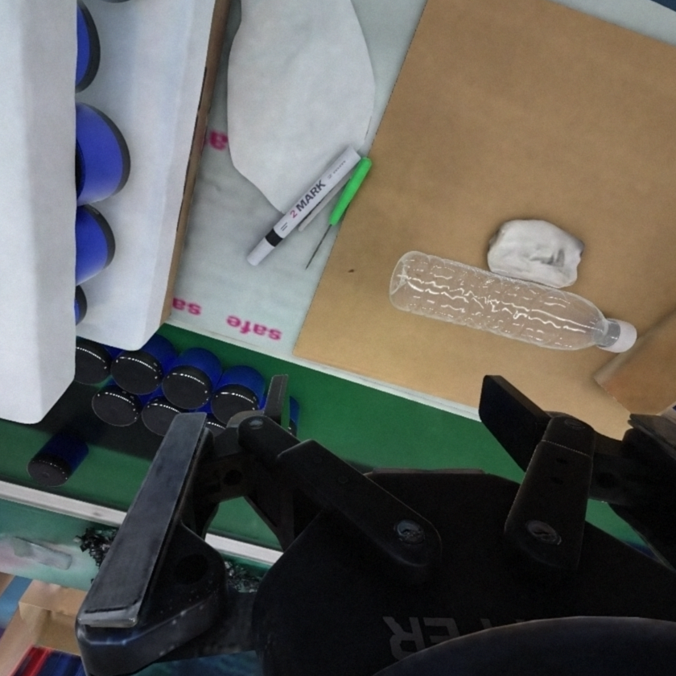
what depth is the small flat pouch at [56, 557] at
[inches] About 26.1 inches.
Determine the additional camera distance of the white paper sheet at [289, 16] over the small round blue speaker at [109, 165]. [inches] 2.4 inches, approximately.
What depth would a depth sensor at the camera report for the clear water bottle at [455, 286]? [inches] It's about 12.5 inches away.
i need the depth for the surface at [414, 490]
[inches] 3.5 inches or so.
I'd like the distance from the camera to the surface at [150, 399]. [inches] That's 16.6 inches.
